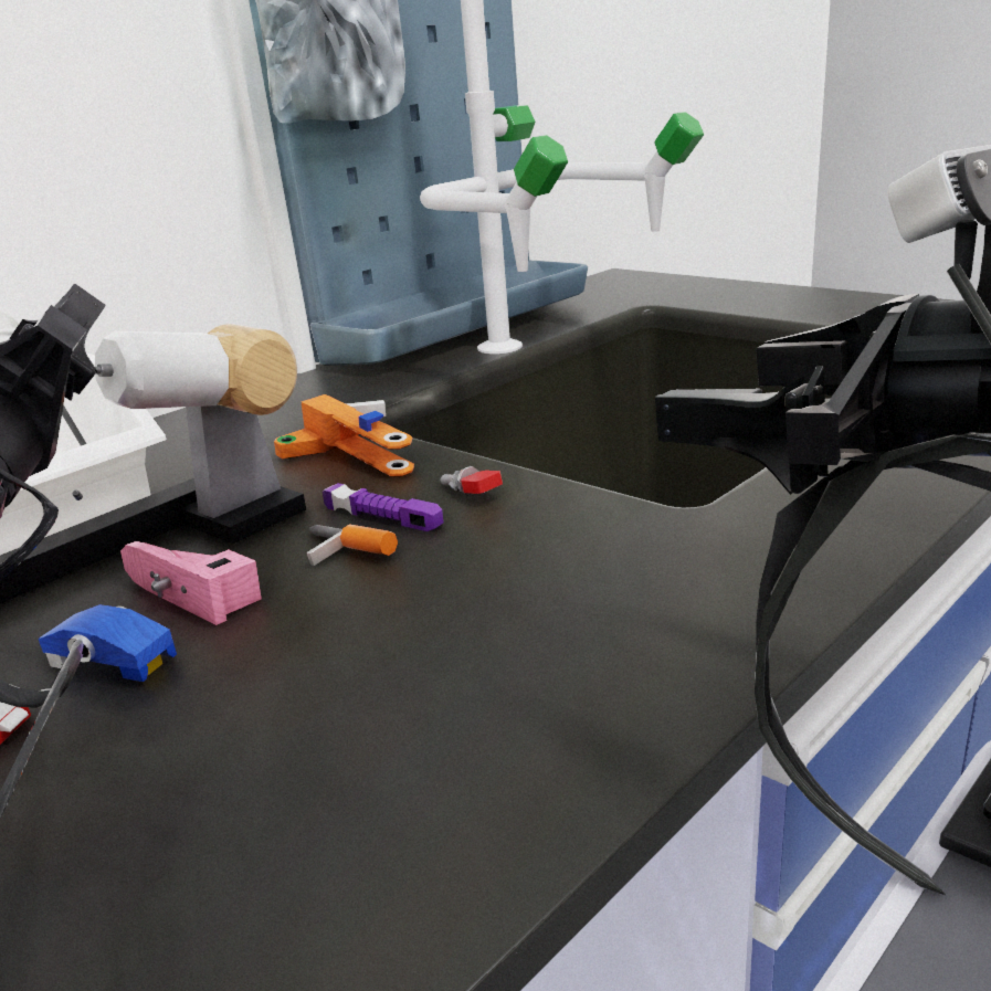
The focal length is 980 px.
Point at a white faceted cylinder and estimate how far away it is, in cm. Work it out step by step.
Position in the image: (137, 357)
Edge pixels: (161, 332), (161, 407)
Span in the image = 407 - 332 = 75 px
True span ≈ 4.7 cm
Depth = focal length * true span / span in the image = 980 * 4.7 / 75 = 61.4 cm
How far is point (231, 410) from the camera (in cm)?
72.0
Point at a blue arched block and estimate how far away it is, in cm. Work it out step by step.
Position in the image: (123, 649)
Edge pixels: (49, 630), (175, 651)
Span in the image = sqrt((175 - 49)^2 + (651 - 630)^2) = 128 px
True span ≈ 7.5 cm
Depth = focal length * true span / span in the image = 980 * 7.5 / 128 = 57.4 cm
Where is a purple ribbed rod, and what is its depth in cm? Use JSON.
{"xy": [398, 512], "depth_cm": 72.6}
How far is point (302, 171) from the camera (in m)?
1.039
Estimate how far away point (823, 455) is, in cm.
35.7
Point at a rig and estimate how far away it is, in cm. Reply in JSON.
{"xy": [262, 372], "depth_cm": 66.3}
